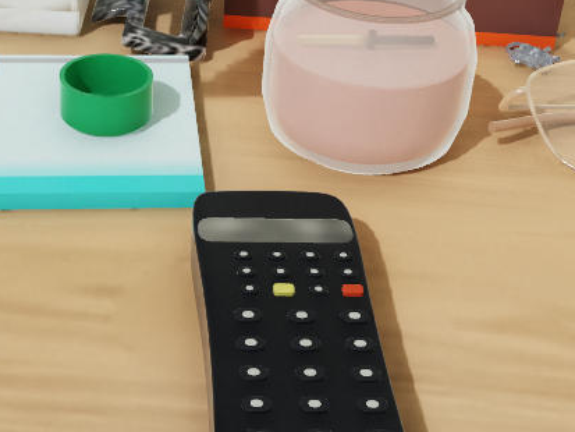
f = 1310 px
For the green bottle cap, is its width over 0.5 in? Yes
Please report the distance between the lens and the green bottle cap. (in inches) About 17.4 in
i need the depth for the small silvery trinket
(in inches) About 19.3 in
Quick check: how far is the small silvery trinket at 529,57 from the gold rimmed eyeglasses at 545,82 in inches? About 1.8 in
